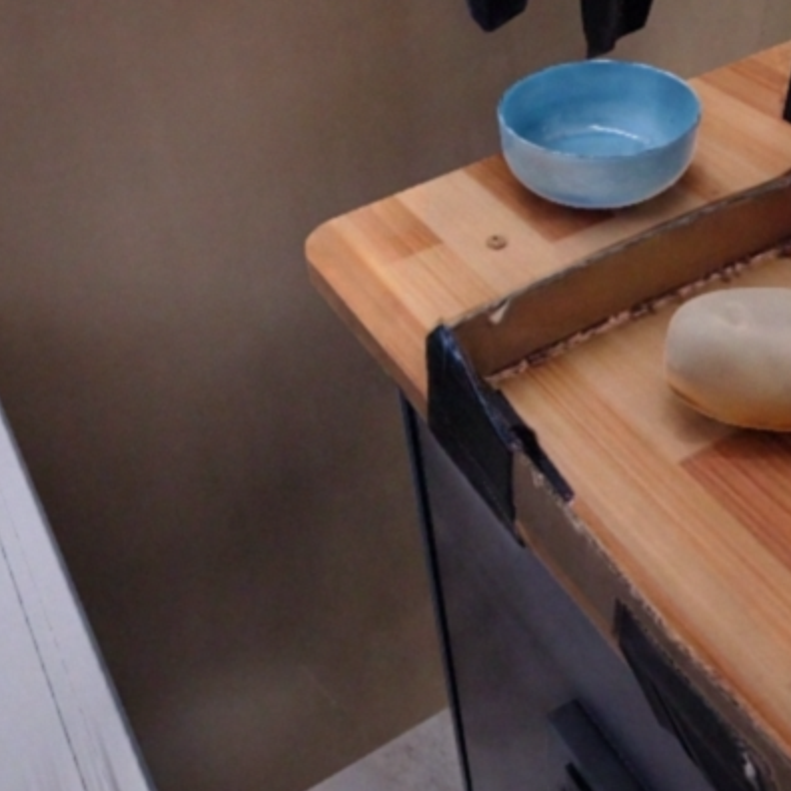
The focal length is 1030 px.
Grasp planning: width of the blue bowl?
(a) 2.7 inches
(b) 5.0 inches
a
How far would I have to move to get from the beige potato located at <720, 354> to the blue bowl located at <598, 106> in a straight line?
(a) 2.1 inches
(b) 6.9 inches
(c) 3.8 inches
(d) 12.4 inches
b
